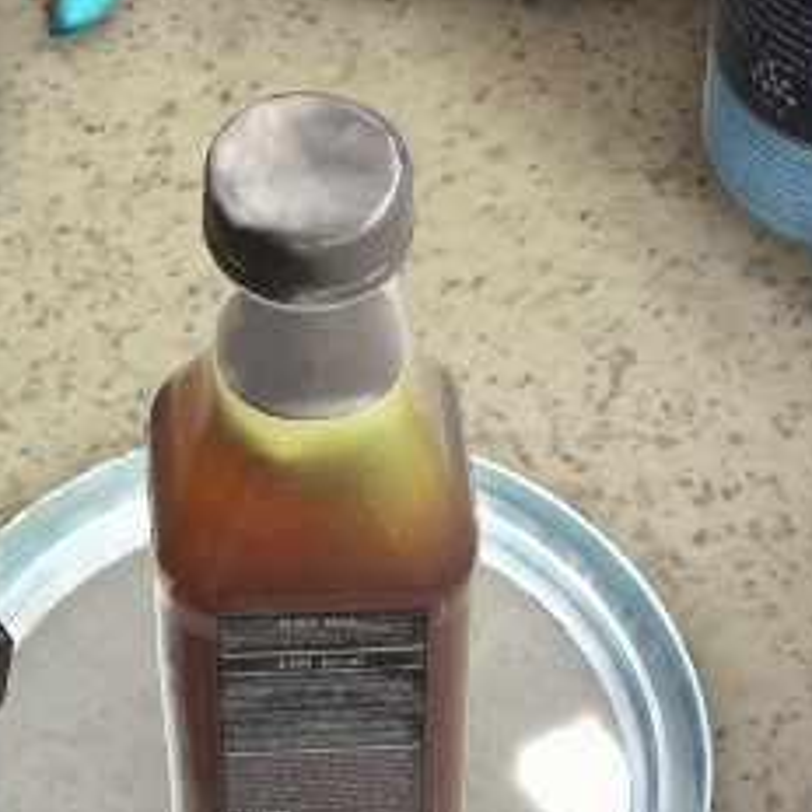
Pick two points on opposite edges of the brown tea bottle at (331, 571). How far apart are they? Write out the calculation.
Actual size: about 6.7 cm
Opposite edges: (154, 585), (478, 561)
Apparent size = sqrt((478 - 154)^2 + (585 - 561)^2) = 325 px
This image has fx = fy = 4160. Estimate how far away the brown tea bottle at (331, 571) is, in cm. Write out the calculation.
Distance from the camera = focal length * actual size / apparent size = 4160 * 6.7 / 325 = 85.8 cm
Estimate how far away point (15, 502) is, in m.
1.017
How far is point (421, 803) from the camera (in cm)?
91.2
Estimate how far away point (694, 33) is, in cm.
109.5
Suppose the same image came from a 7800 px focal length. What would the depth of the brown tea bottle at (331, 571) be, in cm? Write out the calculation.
Distance from the camera = focal length * actual size / apparent size = 7800 * 6.7 / 325 = 160.8 cm
